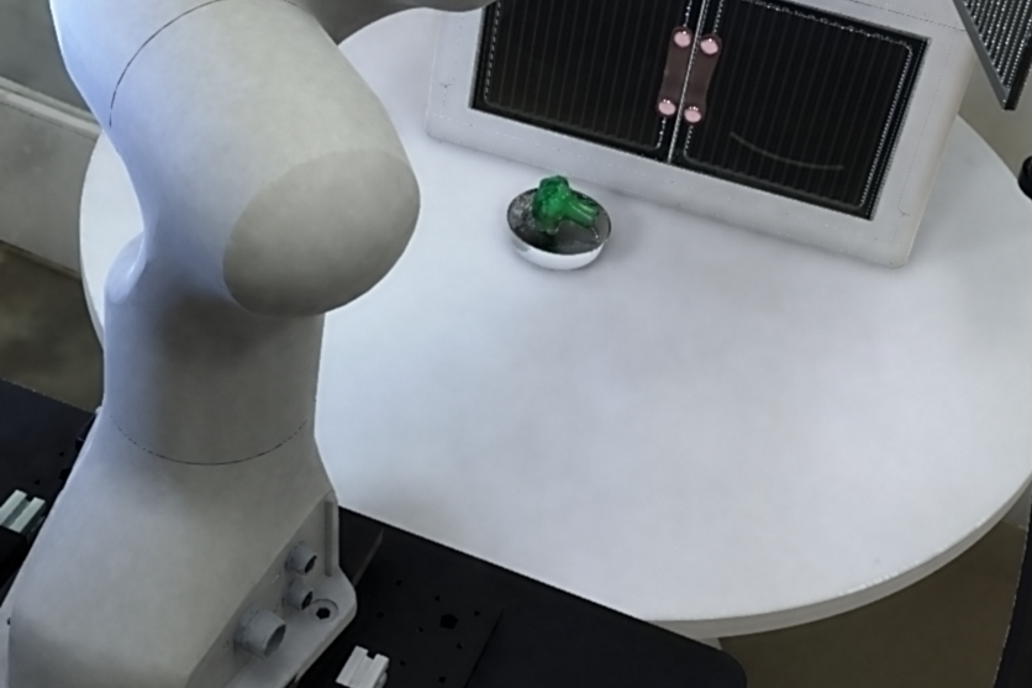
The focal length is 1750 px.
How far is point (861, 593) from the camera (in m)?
1.326
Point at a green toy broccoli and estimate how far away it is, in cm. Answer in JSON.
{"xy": [554, 206], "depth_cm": 155.8}
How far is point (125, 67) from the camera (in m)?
0.779
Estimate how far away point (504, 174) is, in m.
1.651
